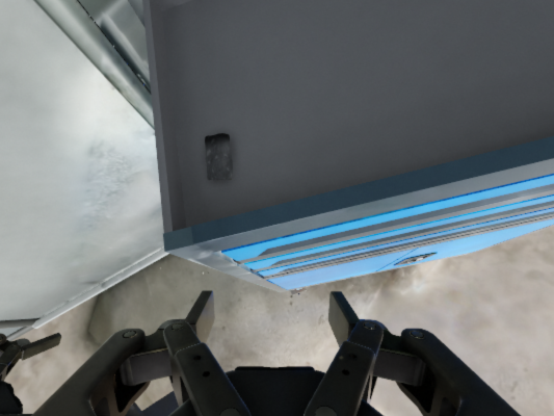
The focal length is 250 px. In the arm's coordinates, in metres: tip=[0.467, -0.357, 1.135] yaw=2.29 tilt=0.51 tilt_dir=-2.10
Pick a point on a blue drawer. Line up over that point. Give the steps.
Blue drawer: at (458, 218)
Where the gripper would land: (307, 300)
Offset right in the image ≈ 0.242 m
Offset up in the image ≈ 0.117 m
Image right, in the arm's axes = (cos(yaw), sin(yaw)) = (cos(2.29), sin(2.29)) = (-0.659, 0.752)
Image up, in the arm's axes = (-sin(yaw), cos(yaw)) = (-0.752, -0.659)
Move = offset right * image right + offset up * image up = 0.242 * (-0.659, 0.752) + 0.117 * (-0.752, -0.659) = (-0.247, 0.105) m
Target = tip + move = (0.467, -0.357) + (-0.247, 0.105) = (0.220, -0.252) m
Length of the move = sqrt((-0.247)^2 + 0.105^2) = 0.268 m
Lined up already (within 0.02 m)? 0.268 >= 0.02, so no
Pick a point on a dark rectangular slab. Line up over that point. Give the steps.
Dark rectangular slab: at (223, 161)
Where the gripper would land: (307, 300)
Offset right in the image ≈ -0.074 m
Offset up in the image ≈ 0.164 m
Image right, in the arm's axes = (cos(yaw), sin(yaw)) = (cos(2.29), sin(2.29)) = (-0.659, 0.752)
Image up, in the arm's axes = (-sin(yaw), cos(yaw)) = (-0.752, -0.659)
Move = offset right * image right + offset up * image up = -0.074 * (-0.659, 0.752) + 0.164 * (-0.752, -0.659) = (-0.075, -0.164) m
Target = tip + move = (0.467, -0.357) + (-0.075, -0.164) = (0.392, -0.521) m
Length of the move = sqrt((-0.075)^2 + (-0.164)^2) = 0.180 m
Lined up already (within 0.02 m)? 0.180 >= 0.02, so no
